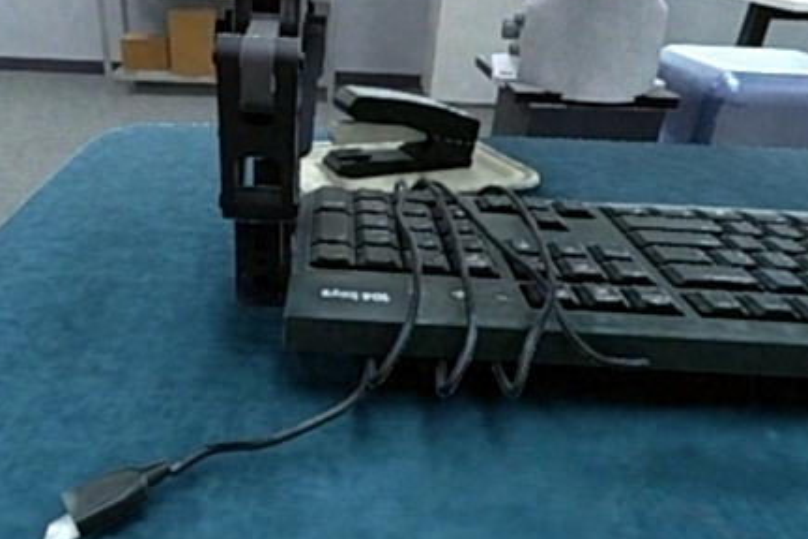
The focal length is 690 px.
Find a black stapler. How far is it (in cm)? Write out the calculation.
Position in the image: (412, 126)
Opposite edges: (395, 175), (409, 95)
Size in pixels = sqrt((409 - 395)^2 + (175 - 95)^2) = 81 px
Physical size ≈ 5.4 cm
Depth = focal length * physical size / size in pixels = 690 * 5.4 / 81 = 46.0 cm
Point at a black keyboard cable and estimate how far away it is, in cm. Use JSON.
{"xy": [116, 493], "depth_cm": 20.2}
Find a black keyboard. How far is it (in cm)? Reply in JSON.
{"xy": [406, 291], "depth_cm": 26.1}
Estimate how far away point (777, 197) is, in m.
0.487
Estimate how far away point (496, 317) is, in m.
0.247
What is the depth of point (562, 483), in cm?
23.1
